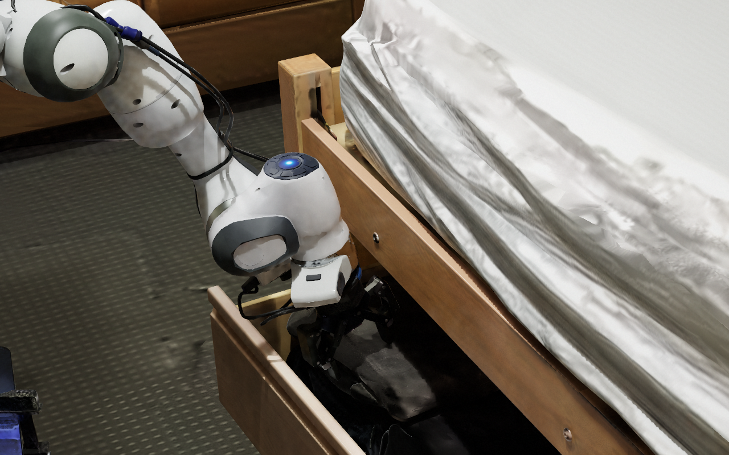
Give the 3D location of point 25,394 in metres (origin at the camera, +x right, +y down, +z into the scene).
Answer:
(-0.431, 0.212, 2.048)

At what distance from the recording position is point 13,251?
3.996 meters

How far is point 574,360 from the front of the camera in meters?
1.717

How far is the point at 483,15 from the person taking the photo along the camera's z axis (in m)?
2.091

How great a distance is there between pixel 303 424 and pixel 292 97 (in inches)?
19.82

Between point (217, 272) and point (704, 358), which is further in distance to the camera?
point (217, 272)

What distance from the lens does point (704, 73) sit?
1907mm

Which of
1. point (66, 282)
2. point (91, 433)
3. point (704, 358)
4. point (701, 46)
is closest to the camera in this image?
point (704, 358)

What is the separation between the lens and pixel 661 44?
6.515 ft

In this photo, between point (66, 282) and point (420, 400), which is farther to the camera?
point (66, 282)

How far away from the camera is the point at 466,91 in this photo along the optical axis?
1.904m

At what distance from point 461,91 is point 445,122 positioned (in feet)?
0.192

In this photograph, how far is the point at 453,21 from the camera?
2.018 m

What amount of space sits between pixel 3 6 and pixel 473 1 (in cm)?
62.3

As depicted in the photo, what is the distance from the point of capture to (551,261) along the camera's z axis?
1.738 m

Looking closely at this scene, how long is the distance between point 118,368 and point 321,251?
1.511 metres

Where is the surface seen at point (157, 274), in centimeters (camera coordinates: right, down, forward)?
(-49.6, 11.3, 386.2)

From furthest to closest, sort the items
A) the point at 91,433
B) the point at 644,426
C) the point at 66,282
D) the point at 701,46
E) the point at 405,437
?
the point at 66,282 → the point at 91,433 → the point at 405,437 → the point at 701,46 → the point at 644,426

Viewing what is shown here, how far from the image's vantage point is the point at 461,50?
1.962 meters

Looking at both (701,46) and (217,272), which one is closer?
(701,46)

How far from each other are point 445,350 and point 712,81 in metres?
0.597

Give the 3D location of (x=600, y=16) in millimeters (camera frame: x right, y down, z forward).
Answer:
(303, -271, 2074)

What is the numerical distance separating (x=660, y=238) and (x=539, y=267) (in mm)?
176
